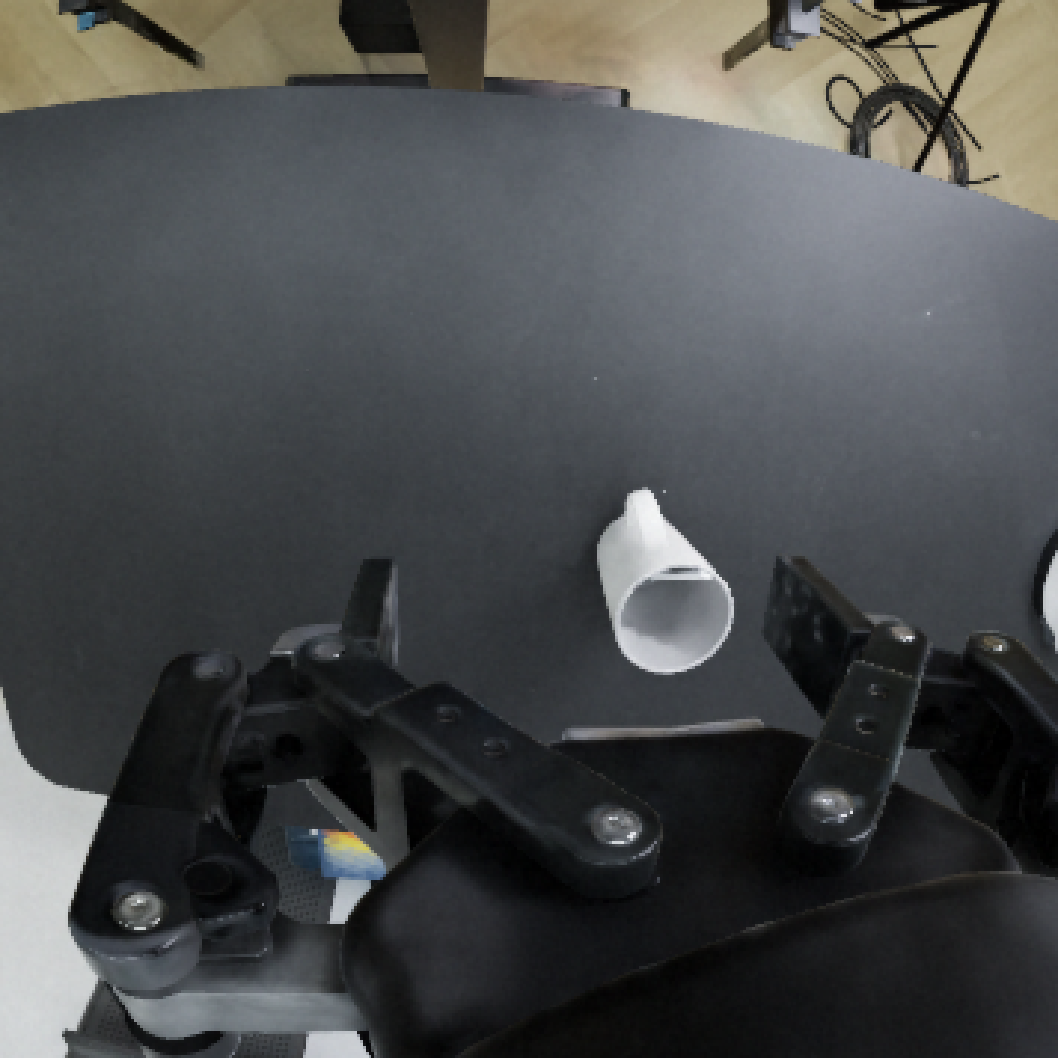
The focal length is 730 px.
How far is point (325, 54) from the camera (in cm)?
110.9
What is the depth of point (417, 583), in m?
0.61
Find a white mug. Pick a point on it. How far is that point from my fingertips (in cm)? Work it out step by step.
Where the fingertips would meet: at (581, 570), depth ≈ 17.1 cm
White mug: at (637, 604), depth ≈ 57.9 cm
Forward = object depth - fingertip depth = 57.9 - 17.1 = 40.8 cm
Right of the fingertips ≈ 10.5 cm
Down from the fingertips ≈ 6.5 cm
Total distance = √(forward² + right² + down²) = √(40.8² + 10.5² + 6.5²) = 42.6 cm
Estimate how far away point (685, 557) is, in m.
0.48
